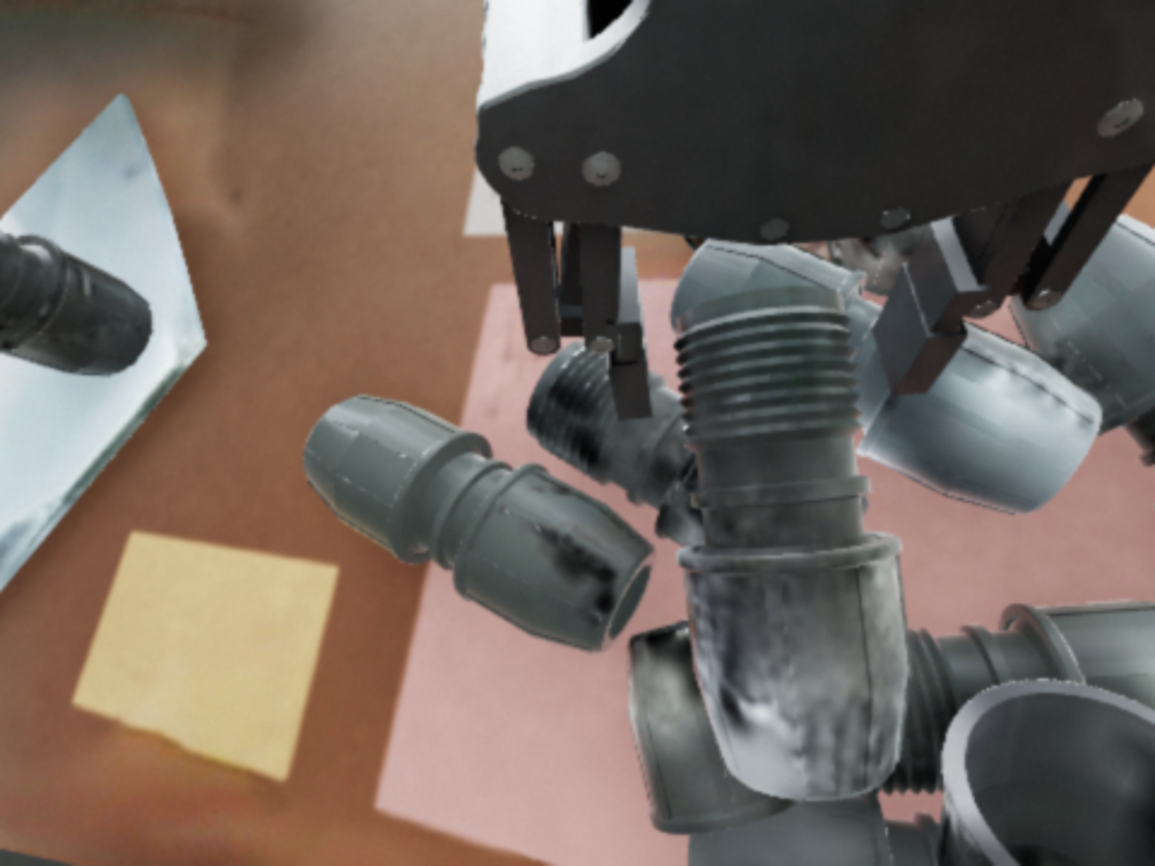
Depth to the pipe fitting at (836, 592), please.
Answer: approximately 11.5 cm
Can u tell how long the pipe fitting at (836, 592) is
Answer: approximately 9.6 cm
